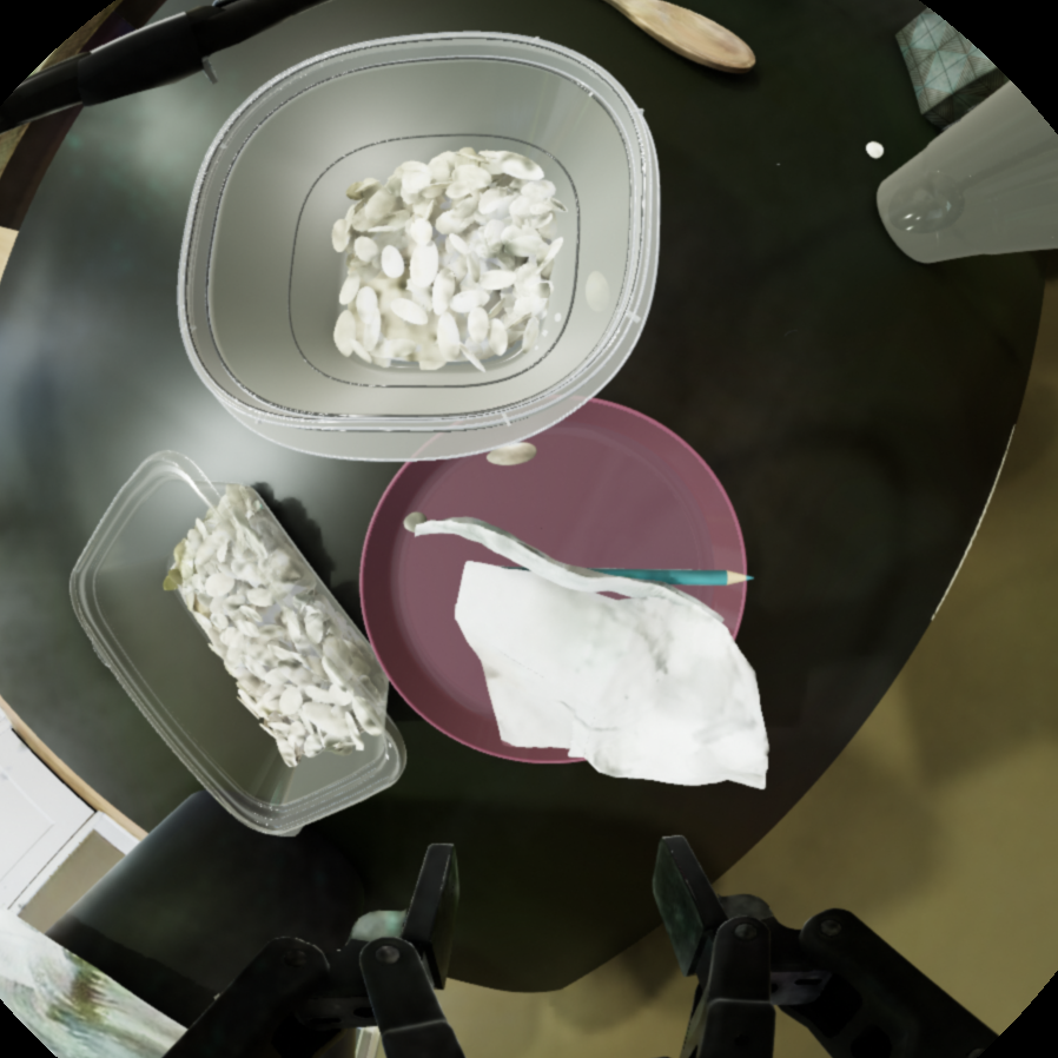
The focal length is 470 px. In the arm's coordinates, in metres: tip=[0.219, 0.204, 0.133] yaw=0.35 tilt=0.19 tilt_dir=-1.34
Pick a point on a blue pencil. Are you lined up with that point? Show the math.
Blue pencil: pixel (656, 574)
Going straight down, the gripper lands at: (545, 687)
Offset right in the image ≈ 0.052 m
Offset up in the image ≈ 0.051 m
Image right, in the arm's axes = (cos(yaw), sin(yaw)) = (cos(0.35), sin(0.35)) = (0.939, 0.343)
Image up, in the arm's axes = (-sin(yaw), cos(yaw)) = (-0.343, 0.939)
Move = offset right · image right + offset up · image up = 0.052 · (0.939, 0.343) + 0.051 · (-0.343, 0.939) = (0.031, 0.066) m
Target = tip + move = (0.219, 0.204) + (0.031, 0.066) = (0.250, 0.270) m
Length of the move = √(0.031² + 0.066²) = 0.073 m
Lined up (within 0.02 m)? 0.073 ≥ 0.02, so no
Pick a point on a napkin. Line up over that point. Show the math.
Napkin: pixel (696, 687)
Going straight down, the gripper lands at: (545, 687)
Offset right in the image ≈ 0.071 m
Offset up in the image ≈ 0.004 m
Image right, in the arm's axes = (cos(yaw), sin(yaw)) = (cos(0.35), sin(0.35)) = (0.939, 0.343)
Image up, in the arm's axes = (-sin(yaw), cos(yaw)) = (-0.343, 0.939)
Move = offset right · image right + offset up · image up = 0.071 · (0.939, 0.343) + 0.004 · (-0.343, 0.939) = (0.065, 0.028) m
Target = tip + move = (0.219, 0.204) + (0.065, 0.028) = (0.284, 0.232) m
Length of the move = √(0.065² + 0.028²) = 0.071 m
Lined up before the move (within 0.02 m)? 0.071 ≥ 0.02, so no
